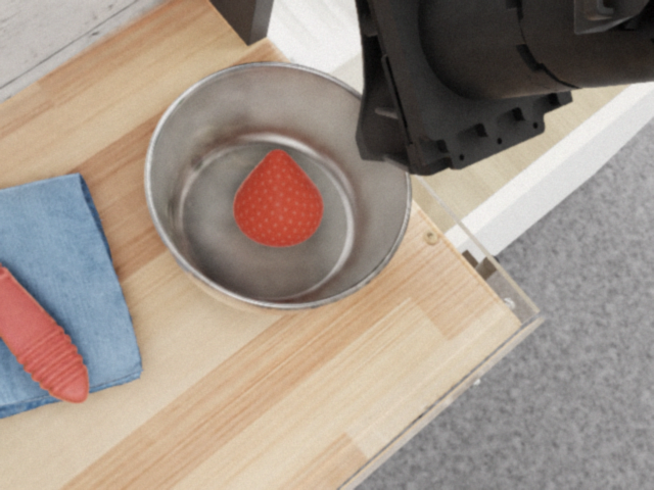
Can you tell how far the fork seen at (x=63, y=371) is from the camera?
45.4 cm
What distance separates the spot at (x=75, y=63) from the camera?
52.5 cm
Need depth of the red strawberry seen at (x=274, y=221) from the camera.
46.0 cm
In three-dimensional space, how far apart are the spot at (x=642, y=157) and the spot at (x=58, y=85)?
91.4 cm
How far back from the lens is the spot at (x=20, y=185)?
49.3 cm
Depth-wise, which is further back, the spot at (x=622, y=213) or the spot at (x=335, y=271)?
the spot at (x=622, y=213)
